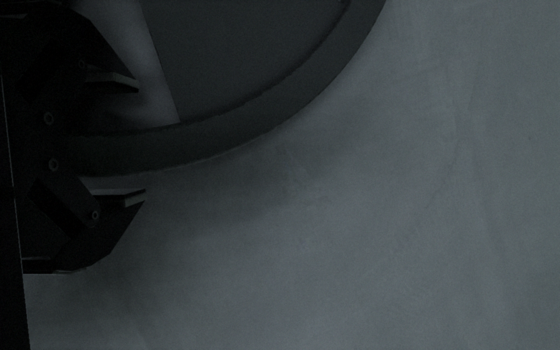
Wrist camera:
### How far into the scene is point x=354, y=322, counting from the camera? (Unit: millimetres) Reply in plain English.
The camera is separated from point x=354, y=322 by 216 mm.

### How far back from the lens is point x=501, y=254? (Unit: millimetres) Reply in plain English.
Point x=501, y=254 has a depth from the camera of 250 mm.

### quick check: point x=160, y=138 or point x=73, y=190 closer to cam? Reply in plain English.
Between point x=160, y=138 and point x=73, y=190, the one that comes first in depth is point x=73, y=190.

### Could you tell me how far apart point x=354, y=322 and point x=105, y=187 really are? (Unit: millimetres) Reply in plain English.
The actual distance between point x=354, y=322 and point x=105, y=187 is close to 175 mm.

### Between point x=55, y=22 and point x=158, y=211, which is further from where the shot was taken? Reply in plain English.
Of the two, point x=158, y=211 and point x=55, y=22, the farther is point x=158, y=211.

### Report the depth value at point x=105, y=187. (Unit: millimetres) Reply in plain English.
Point x=105, y=187 has a depth from the camera of 164 mm.

